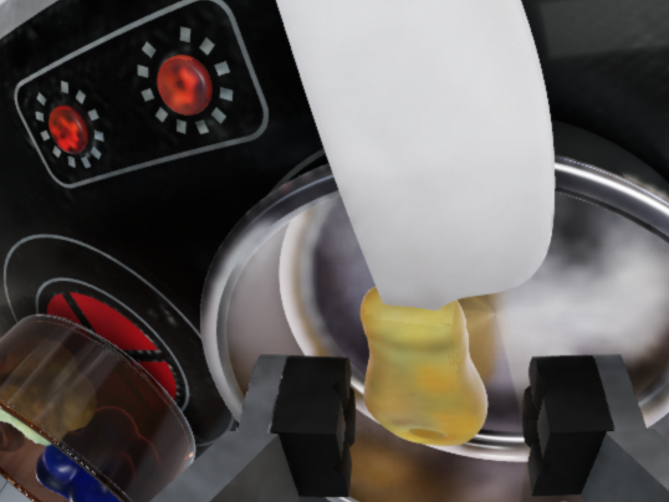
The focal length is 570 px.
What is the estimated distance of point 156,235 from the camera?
12.9 cm

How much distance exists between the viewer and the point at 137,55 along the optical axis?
0.335ft

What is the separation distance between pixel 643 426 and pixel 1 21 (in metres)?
0.147

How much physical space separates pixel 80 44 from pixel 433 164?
0.280 feet

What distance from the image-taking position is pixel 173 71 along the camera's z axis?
0.099 metres

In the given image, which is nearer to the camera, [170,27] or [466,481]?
[170,27]

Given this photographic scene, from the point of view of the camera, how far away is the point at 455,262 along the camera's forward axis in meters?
0.072

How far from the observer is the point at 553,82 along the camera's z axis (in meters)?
0.079

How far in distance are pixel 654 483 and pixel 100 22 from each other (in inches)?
4.81

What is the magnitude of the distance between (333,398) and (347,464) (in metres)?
0.013

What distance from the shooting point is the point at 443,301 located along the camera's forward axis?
0.080 m

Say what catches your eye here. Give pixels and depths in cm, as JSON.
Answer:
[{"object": "toy knife", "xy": [427, 103], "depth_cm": 5.3}]

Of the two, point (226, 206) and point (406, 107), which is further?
point (226, 206)

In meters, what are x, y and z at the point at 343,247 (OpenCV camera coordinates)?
(0.002, -0.001, 0.111)

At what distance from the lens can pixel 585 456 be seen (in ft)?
0.239

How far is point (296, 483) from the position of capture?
0.084 metres

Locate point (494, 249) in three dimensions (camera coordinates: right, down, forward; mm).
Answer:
(19, 0, 68)

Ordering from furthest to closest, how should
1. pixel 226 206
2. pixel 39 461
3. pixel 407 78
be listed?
pixel 39 461, pixel 226 206, pixel 407 78
